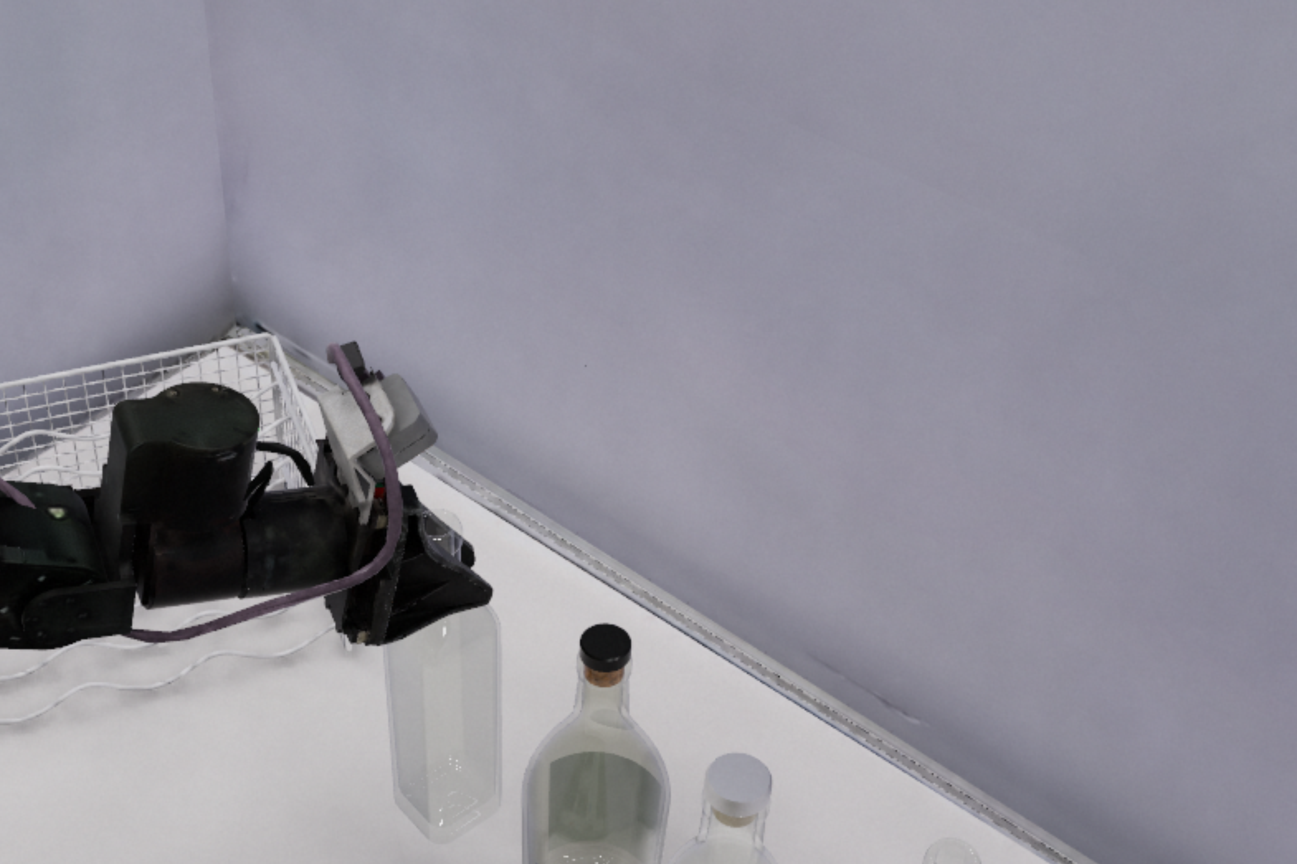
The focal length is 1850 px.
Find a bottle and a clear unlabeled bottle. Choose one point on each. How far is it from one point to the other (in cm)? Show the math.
Bottle: at (567, 854), depth: about 108.7 cm
Clear unlabeled bottle: at (438, 726), depth: about 111.9 cm
Offset in the image plane: about 10.5 cm
Depth offset = 111.9 - 108.7 = 3.2 cm
Distance = sqrt(offset in the image plane^2 + depth offset^2) = sqrt(10.5^2 + 3.2^2) = 11.0 cm
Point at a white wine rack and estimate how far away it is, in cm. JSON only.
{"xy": [298, 402], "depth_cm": 134.3}
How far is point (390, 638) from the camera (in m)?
1.048
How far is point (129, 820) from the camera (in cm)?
122.7
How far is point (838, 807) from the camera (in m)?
1.268
